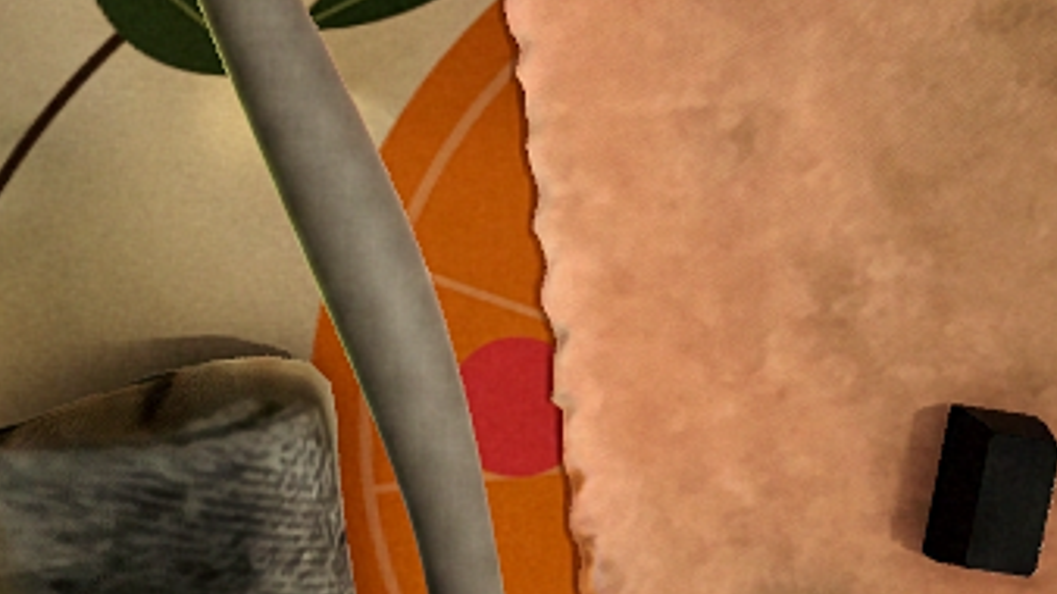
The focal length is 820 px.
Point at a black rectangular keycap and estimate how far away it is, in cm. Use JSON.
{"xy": [986, 504], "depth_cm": 15.9}
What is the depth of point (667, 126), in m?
0.16
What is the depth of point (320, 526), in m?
0.16
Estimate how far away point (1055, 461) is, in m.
0.16
